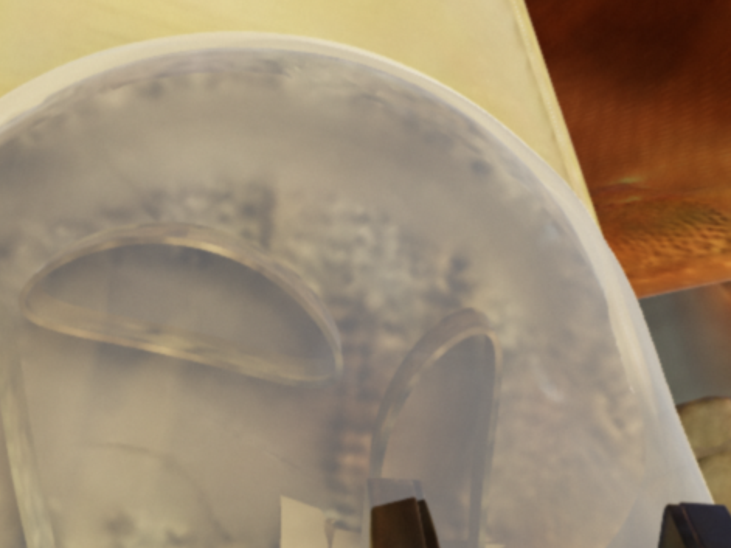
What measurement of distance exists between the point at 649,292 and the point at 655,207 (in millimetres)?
30

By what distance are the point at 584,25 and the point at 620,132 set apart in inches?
2.68

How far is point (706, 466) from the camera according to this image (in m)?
0.344

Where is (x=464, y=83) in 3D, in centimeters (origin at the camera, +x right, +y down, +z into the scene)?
(2.5, -4.9, 36.0)

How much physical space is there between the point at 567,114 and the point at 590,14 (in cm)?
4.5

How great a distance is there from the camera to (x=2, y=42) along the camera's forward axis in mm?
353

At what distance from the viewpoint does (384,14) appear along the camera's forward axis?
356 mm

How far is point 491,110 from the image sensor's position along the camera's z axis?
0.362 metres

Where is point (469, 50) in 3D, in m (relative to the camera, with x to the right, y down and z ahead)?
(0.027, -0.057, 0.359)

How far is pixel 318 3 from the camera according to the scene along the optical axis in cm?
35.5

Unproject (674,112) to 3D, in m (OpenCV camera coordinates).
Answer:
(0.103, -0.054, 0.470)

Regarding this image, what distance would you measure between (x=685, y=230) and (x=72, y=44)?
191mm

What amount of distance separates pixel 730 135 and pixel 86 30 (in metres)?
0.204

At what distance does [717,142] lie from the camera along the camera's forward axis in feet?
1.448

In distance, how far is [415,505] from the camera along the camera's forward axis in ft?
0.516

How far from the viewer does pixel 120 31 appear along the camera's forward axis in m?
0.354

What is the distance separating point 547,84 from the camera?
360 millimetres
